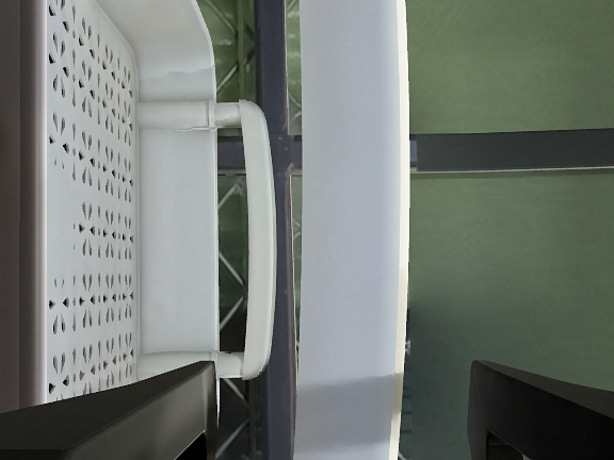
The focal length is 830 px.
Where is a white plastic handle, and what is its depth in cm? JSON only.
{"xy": [344, 187], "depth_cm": 13.5}
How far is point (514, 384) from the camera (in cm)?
11.4
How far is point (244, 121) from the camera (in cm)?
55.8
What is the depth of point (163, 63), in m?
0.558
